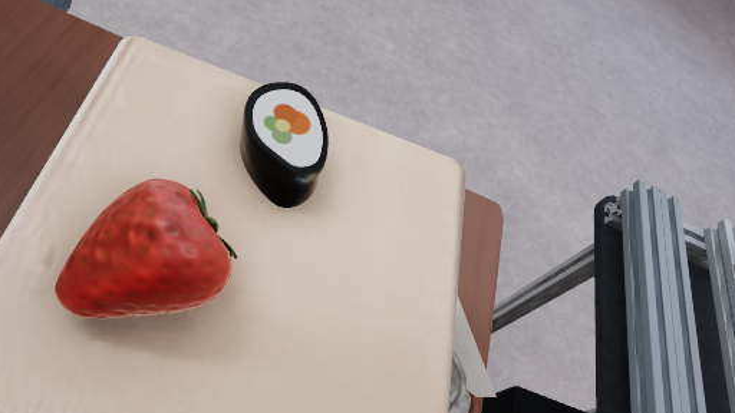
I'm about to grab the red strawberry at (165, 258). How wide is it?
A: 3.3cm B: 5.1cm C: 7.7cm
A
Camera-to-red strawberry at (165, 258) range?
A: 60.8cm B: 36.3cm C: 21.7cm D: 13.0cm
D
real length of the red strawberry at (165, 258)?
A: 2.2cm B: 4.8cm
B
